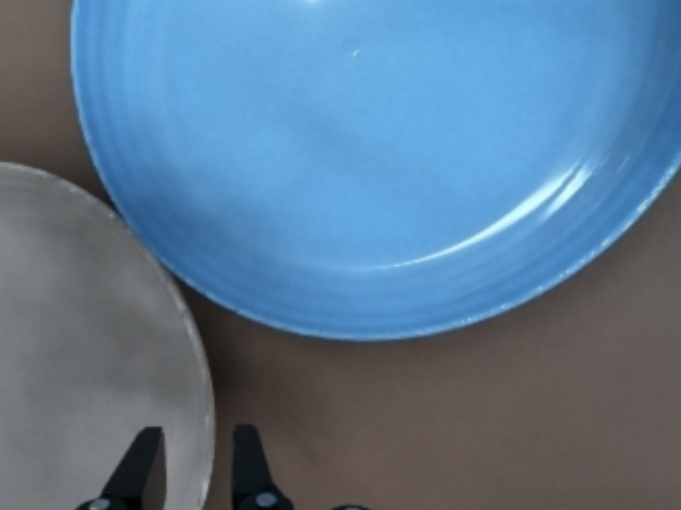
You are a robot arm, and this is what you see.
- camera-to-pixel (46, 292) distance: 20.4 cm
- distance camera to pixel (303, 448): 20.4 cm
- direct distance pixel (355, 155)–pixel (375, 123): 1.3 cm
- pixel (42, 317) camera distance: 20.5 cm
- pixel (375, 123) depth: 18.3 cm
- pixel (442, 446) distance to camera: 19.7 cm
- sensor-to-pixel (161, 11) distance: 18.5 cm
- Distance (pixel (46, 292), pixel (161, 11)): 12.9 cm
